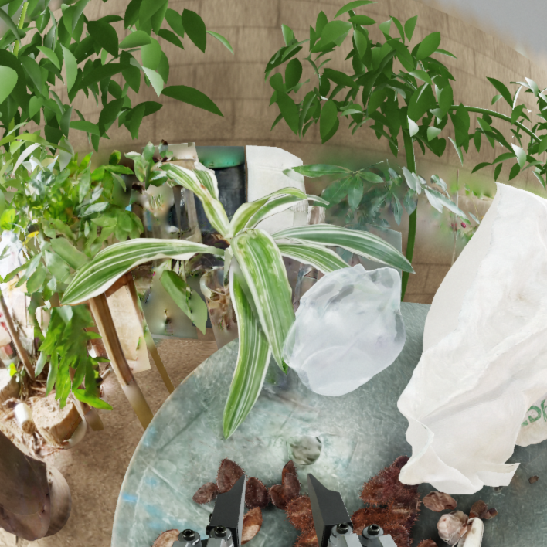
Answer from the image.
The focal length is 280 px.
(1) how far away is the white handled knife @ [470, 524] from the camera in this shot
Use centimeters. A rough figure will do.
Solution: Roughly 16 cm.
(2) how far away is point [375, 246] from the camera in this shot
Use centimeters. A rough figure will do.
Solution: Roughly 53 cm.
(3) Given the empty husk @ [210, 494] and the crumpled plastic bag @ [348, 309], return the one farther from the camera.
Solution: The crumpled plastic bag.
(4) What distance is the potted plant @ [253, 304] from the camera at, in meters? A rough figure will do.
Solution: Roughly 0.40 m.
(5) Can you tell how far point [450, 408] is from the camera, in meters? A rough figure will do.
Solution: Roughly 0.26 m.
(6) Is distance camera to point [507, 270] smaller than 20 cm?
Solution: No.
